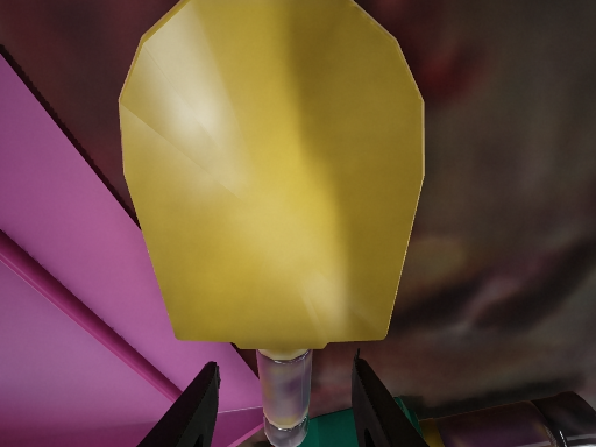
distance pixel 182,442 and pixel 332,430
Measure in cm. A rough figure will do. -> 10
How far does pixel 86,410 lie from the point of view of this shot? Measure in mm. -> 137
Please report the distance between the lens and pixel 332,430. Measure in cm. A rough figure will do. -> 13
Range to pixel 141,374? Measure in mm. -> 112
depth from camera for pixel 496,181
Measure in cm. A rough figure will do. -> 7
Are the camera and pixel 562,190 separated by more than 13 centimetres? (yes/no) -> No.
